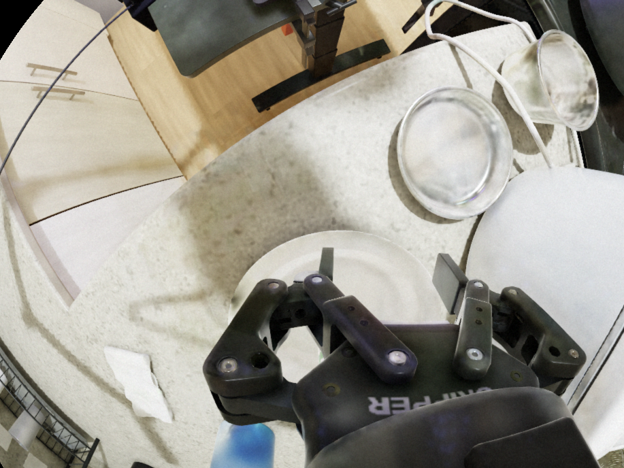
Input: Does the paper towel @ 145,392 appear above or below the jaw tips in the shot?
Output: below
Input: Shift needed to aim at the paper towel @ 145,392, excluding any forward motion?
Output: left 0.342 metres, then down 0.257 metres
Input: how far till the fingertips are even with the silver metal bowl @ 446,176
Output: 0.118 metres
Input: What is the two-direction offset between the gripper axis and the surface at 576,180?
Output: right 0.180 metres, then up 0.064 metres
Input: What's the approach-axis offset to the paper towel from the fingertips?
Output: 0.041 metres
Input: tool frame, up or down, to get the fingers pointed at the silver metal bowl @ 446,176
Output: up
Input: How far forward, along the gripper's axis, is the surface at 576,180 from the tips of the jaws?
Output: 0.030 metres
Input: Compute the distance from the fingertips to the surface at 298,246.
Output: 0.094 metres
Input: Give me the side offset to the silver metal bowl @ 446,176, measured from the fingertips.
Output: right 0.082 metres
